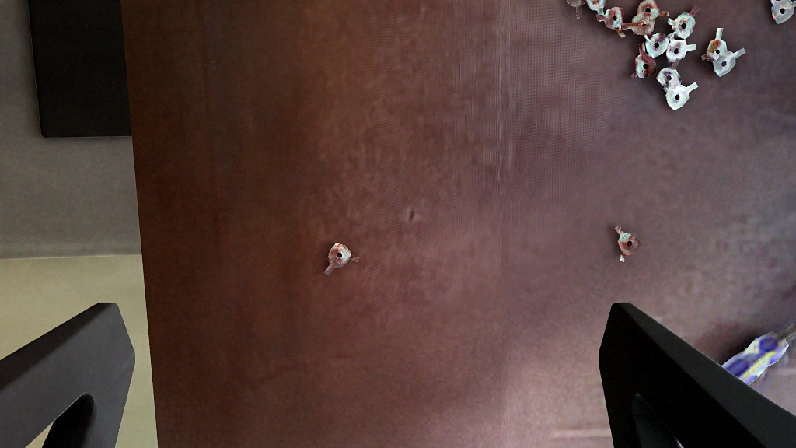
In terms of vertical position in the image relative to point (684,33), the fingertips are further down.
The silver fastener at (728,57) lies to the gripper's right.
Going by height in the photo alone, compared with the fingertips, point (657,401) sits lower.
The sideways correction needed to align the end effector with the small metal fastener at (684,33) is 4.8 in right.
